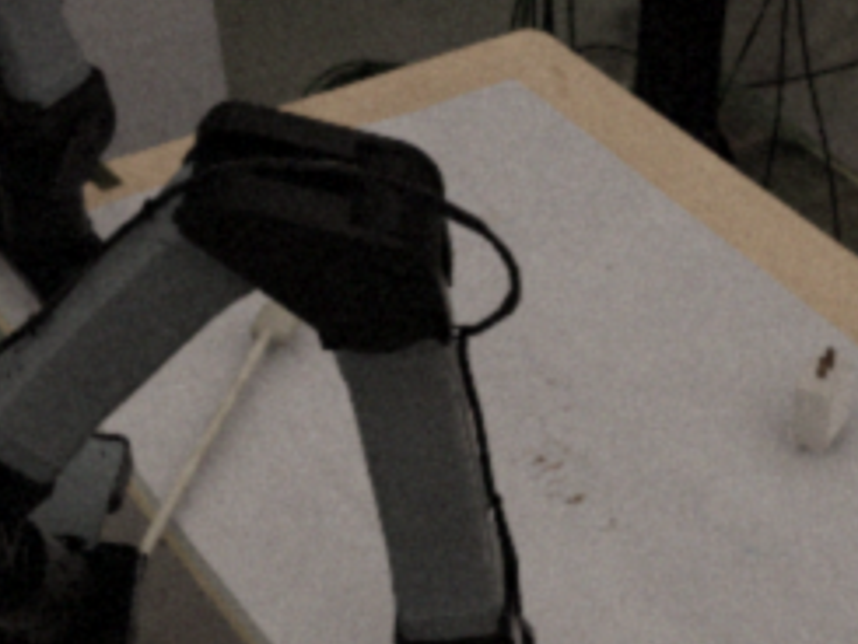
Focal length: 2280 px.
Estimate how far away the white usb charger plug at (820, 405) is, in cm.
155.8
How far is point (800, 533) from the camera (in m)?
1.472
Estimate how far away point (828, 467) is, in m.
1.525
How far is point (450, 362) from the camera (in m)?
1.083
